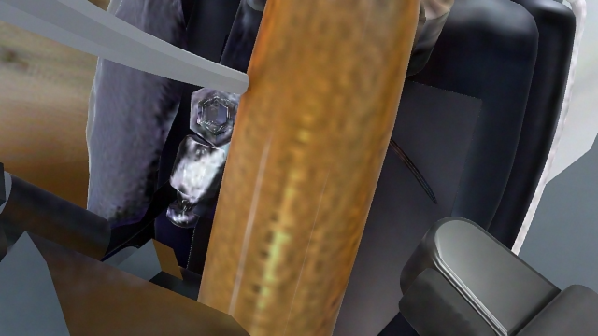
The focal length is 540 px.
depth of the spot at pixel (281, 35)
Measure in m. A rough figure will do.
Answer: 0.07 m, roughly.
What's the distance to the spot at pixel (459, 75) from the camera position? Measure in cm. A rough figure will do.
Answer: Its depth is about 16 cm.
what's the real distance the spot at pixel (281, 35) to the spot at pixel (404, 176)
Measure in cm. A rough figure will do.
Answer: Just about 10 cm.
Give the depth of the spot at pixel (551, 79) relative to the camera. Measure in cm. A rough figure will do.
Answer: Approximately 17 cm.
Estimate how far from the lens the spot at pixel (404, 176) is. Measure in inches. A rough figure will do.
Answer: I'd estimate 6 in.
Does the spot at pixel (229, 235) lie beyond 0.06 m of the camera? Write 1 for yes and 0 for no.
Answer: 1
